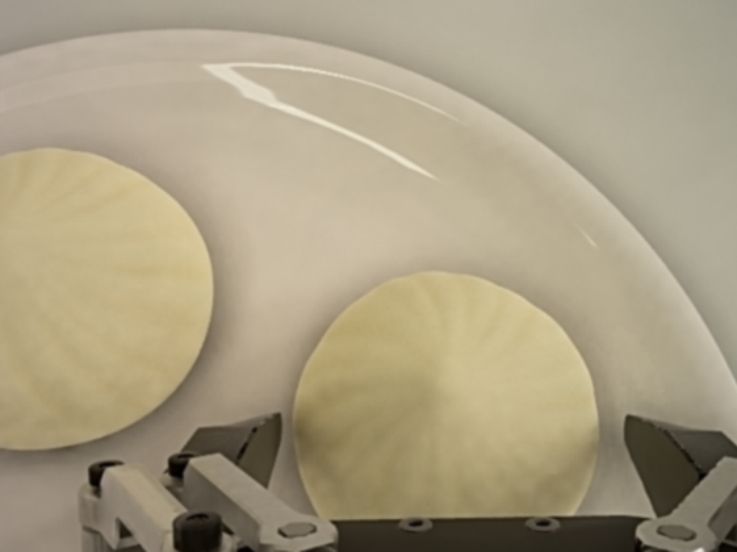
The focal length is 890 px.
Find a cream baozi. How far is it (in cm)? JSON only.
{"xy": [44, 305], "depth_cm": 20.9}
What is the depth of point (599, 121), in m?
0.292
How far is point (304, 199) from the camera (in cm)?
27.0
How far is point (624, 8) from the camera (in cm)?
31.0
